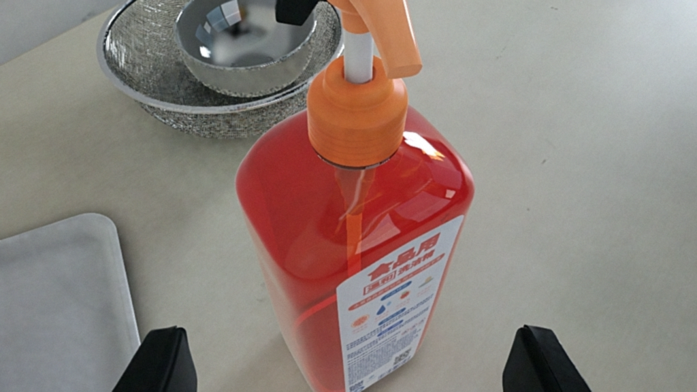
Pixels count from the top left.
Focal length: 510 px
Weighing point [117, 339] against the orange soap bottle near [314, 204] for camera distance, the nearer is the orange soap bottle near [314, 204].
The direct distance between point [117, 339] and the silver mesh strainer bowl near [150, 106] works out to 18.1 centimetres.
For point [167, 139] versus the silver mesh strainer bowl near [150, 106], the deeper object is point [167, 139].
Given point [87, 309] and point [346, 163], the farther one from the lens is point [87, 309].
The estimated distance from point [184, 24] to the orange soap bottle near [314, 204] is 37.7 centimetres.
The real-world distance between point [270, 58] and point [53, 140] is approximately 22.2 centimetres.
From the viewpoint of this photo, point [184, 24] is 48.9 centimetres away.
